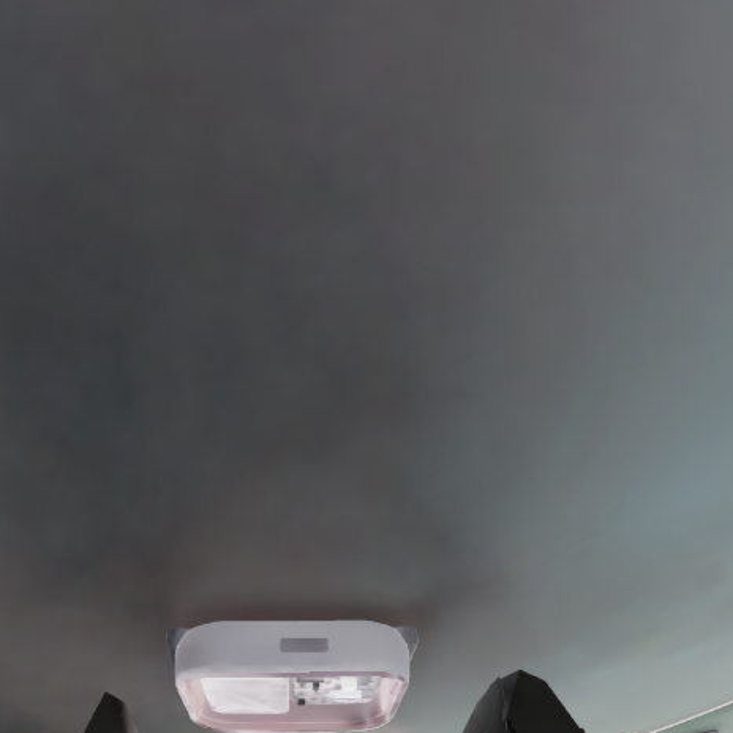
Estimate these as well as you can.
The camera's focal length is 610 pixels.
### What depth would a depth sensor at the camera report for point x=348, y=639? Answer in metres. Answer in JSON.
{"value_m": 0.099}

### What depth would a depth sensor at the camera report for point x=288, y=634? Answer in metres. Answer in JSON.
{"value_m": 0.098}

### What depth would a depth sensor at the camera report for point x=269, y=640? Answer in metres. Answer in JSON.
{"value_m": 0.097}

